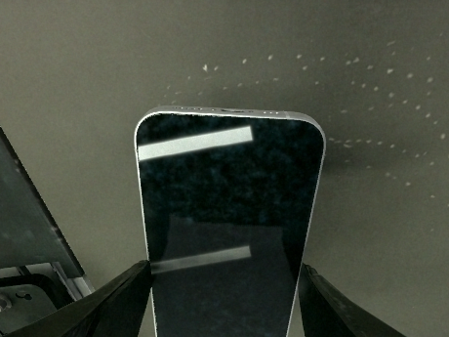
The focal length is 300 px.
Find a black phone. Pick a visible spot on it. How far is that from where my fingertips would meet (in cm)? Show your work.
Where the fingertips would meet: at (225, 255), depth ≈ 13.4 cm
Black phone: at (233, 165), depth ≈ 11.2 cm
Forward = object depth - fingertip depth = 11.2 - 13.4 = -2.2 cm
Right of the fingertips ≈ 0.4 cm
Down from the fingertips ≈ -4.0 cm
Straight-line distance = sqrt(forward^2 + right^2 + down^2) = sqrt((-2.2)^2 + 0.4^2 + (-4.0)^2) = 4.6 cm
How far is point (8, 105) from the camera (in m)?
0.18
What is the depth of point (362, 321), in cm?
8.6
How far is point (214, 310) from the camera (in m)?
0.15
